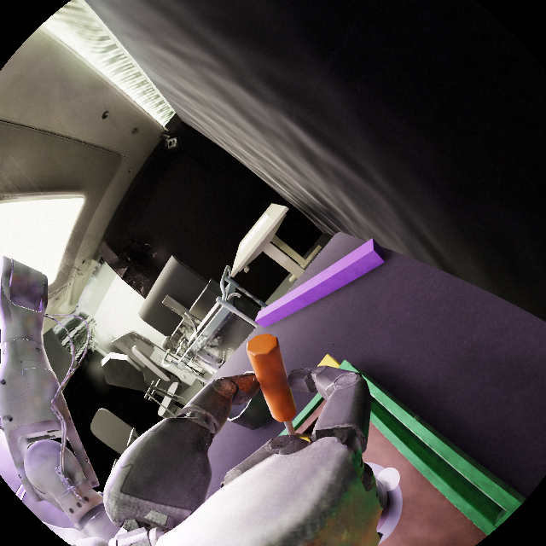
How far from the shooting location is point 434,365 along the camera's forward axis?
17.4cm

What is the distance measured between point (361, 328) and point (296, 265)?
1.398 meters

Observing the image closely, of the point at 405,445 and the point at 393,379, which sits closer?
the point at 405,445

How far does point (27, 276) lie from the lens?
0.783 ft

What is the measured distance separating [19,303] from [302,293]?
52.4 centimetres

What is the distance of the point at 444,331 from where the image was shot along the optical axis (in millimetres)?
187

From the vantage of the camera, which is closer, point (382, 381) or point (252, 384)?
point (252, 384)

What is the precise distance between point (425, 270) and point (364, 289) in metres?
0.108

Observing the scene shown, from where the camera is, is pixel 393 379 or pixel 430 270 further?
pixel 430 270

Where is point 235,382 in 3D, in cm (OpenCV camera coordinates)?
(-2.3, 6.6, 13.0)

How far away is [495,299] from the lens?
0.150m

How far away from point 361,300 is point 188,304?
1.387 m

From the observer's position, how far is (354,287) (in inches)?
14.72

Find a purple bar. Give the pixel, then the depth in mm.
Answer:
(314, 287), 428 mm

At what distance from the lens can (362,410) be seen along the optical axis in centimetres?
7.8

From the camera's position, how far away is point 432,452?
11.3 cm

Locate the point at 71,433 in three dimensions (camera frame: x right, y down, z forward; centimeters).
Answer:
(-25.3, 20.1, 16.4)

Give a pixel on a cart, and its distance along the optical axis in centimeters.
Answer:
[187, 328], 152.2 centimeters

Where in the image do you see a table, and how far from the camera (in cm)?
(270, 226), 151.6 cm

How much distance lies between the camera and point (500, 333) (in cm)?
12.9
